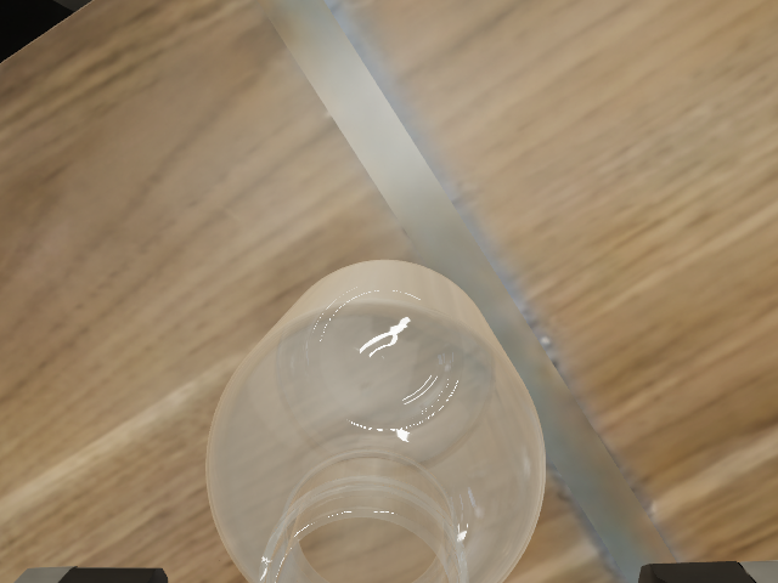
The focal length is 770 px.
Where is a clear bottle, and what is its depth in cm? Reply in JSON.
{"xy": [322, 406], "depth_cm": 11.8}
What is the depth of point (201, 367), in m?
0.23
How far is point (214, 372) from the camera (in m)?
0.23
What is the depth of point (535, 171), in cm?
22.4
